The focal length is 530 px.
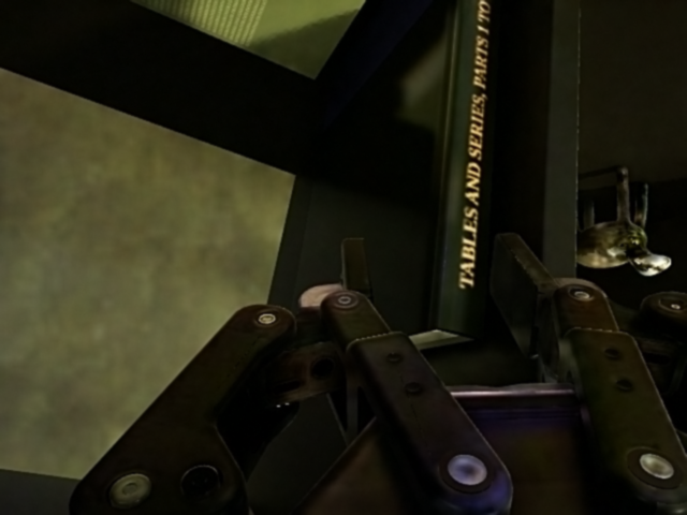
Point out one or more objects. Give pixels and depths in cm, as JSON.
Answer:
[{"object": "animal figurine", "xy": [625, 243], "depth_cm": 45.1}]

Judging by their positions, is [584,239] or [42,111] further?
[42,111]

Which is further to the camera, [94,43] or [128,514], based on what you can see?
[94,43]

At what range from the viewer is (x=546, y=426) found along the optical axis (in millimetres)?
88

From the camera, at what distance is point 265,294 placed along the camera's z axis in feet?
1.840

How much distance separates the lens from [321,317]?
0.398 feet

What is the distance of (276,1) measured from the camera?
0.274 m

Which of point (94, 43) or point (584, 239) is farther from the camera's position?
point (584, 239)

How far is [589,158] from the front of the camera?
0.469 meters

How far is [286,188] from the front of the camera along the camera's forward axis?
1.979ft

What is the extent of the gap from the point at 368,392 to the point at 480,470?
26 millimetres

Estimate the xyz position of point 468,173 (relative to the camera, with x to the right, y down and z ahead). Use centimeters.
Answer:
(4.9, -3.3, 20.8)

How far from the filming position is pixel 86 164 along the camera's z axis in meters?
0.520

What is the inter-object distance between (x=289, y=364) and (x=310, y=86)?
1.195 ft

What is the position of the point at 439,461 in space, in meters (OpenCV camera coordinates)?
(0.013, 0.028, 0.073)

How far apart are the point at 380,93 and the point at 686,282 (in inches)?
15.32

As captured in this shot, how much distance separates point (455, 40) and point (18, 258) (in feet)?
1.413

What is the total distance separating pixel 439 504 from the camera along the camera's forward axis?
6.8 centimetres
